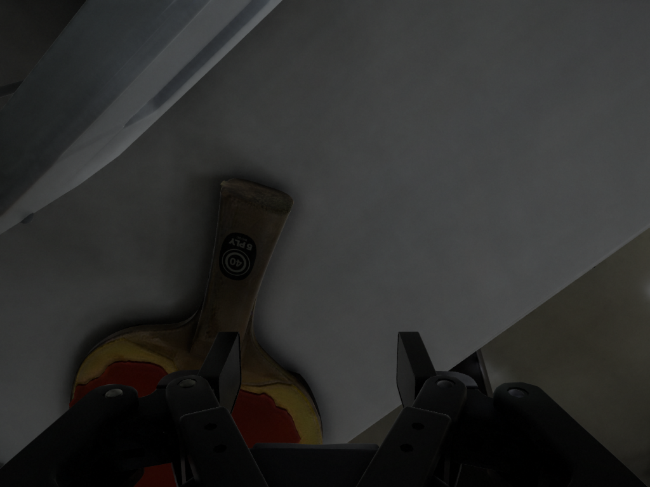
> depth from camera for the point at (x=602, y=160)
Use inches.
9.0 in
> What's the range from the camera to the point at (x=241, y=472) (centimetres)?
10.6 cm
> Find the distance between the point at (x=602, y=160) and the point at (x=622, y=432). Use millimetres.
1408 mm
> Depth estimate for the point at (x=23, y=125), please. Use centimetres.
10.8 cm
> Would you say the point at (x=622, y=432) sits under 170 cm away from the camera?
yes
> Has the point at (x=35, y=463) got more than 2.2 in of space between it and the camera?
yes
